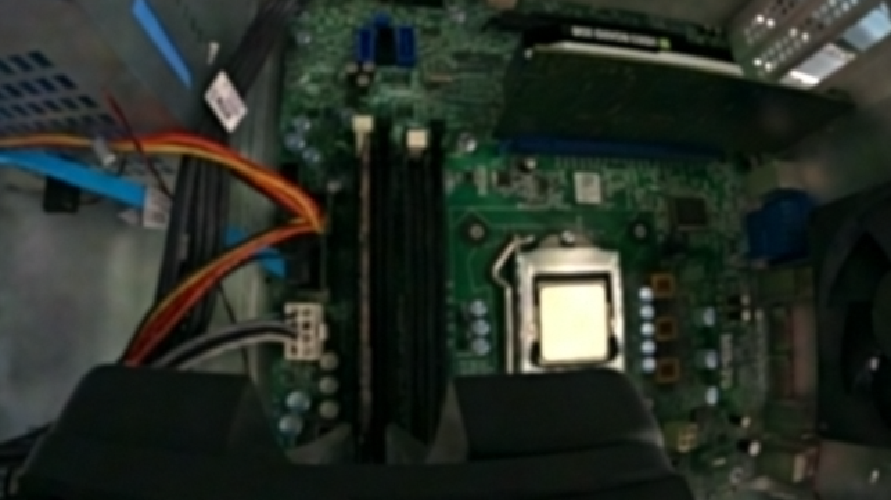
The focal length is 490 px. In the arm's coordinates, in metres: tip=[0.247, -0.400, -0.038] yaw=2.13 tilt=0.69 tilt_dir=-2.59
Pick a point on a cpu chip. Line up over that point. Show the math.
Cpu chip: pixel (575, 344)
Spot straight below the gripper: (370, 420)
Offset right in the picture ≈ 0.080 m
Offset up in the picture ≈ 0.026 m
Picture right, in the arm's axes = (cos(yaw), sin(yaw)) = (cos(2.13), sin(2.13)) = (-0.531, 0.848)
Picture up, in the arm's axes = (-sin(yaw), cos(yaw)) = (-0.848, -0.531)
Move = offset right × picture right + offset up × picture up = 0.080 × (-0.531, 0.848) + 0.026 × (-0.848, -0.531) = (-0.065, 0.054) m
New position = tip + move = (0.247, -0.400) + (-0.065, 0.054) = (0.182, -0.346) m
Length of the move = √((-0.065)² + 0.054²) = 0.085 m
Lined up already (within 0.02 m)? 0.085 ≥ 0.02, so no
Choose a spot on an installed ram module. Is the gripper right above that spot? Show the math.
Installed ram module: pixel (363, 320)
Spot straight below the gripper: (370, 420)
Offset right in the picture ≈ -0.001 m
Offset up in the picture ≈ 0.037 m
Picture right, in the arm's axes = (cos(yaw), sin(yaw)) = (cos(2.13), sin(2.13)) = (-0.531, 0.848)
Picture up, in the arm's axes = (-sin(yaw), cos(yaw)) = (-0.848, -0.531)
Move = offset right × picture right + offset up × picture up = -0.001 × (-0.531, 0.848) + 0.037 × (-0.848, -0.531) = (-0.031, -0.020) m
New position = tip + move = (0.247, -0.400) + (-0.031, -0.020) = (0.216, -0.420) m
Length of the move = √((-0.031)² + (-0.020)²) = 0.037 m
Lined up (within 0.02 m)? 0.037 ≥ 0.02, so no
